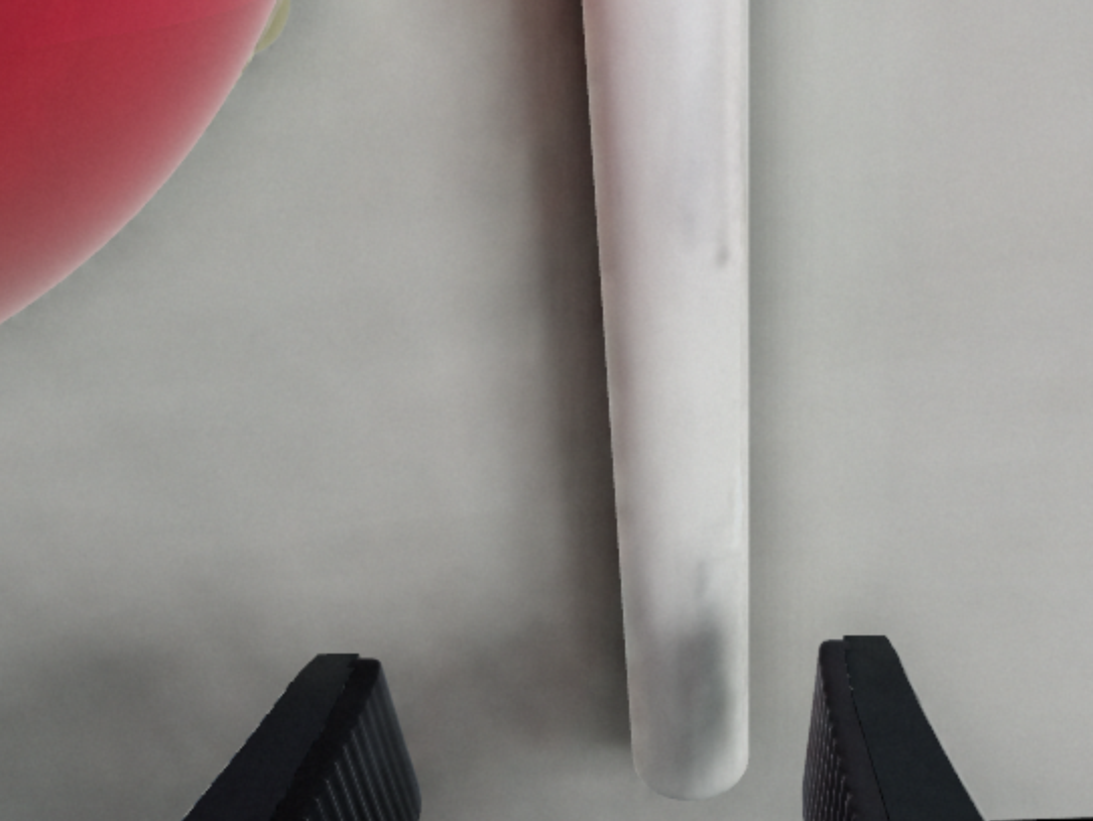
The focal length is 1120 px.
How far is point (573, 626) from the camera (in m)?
0.144
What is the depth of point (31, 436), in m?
0.143
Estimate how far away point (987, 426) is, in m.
0.121
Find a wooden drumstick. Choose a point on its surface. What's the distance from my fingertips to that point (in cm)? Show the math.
Where the fingertips would meet: at (606, 743), depth ≈ 11.1 cm
Wooden drumstick: at (694, 509), depth ≈ 11.5 cm
Forward = object depth - fingertip depth = 11.5 - 11.1 = 0.4 cm
Right of the fingertips ≈ 0.9 cm
Down from the fingertips ≈ -2.3 cm
Total distance = √(forward² + right² + down²) = √(0.4² + 0.9² + (-2.3)²) = 2.5 cm
